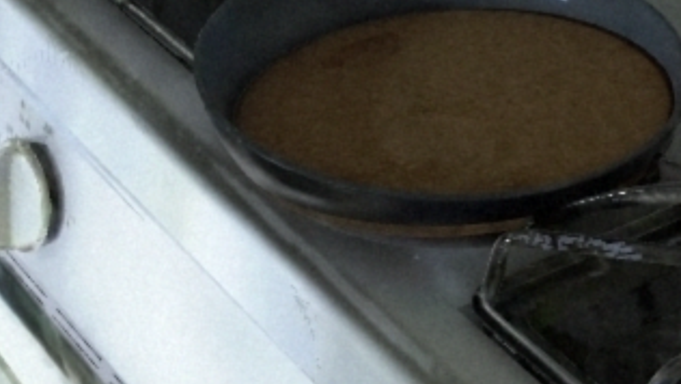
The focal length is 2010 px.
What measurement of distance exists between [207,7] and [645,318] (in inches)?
12.74

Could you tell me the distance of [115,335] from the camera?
921mm

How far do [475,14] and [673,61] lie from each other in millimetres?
106

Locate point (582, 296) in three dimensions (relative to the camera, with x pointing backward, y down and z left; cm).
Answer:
(-79.1, 4.1, -9.5)

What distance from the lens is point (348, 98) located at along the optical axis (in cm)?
85.2

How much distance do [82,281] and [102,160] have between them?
68 mm

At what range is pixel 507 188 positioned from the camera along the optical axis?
30.56 inches

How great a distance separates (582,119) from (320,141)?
0.107 metres

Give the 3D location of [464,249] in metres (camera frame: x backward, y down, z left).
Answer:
(-0.807, 0.023, -0.050)

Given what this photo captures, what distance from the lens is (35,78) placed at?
95.7 centimetres

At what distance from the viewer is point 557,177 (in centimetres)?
78.1

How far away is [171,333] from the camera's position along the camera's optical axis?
0.873 m

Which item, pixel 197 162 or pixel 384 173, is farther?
pixel 197 162

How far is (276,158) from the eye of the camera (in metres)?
0.774

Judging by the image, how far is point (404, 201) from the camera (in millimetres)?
756
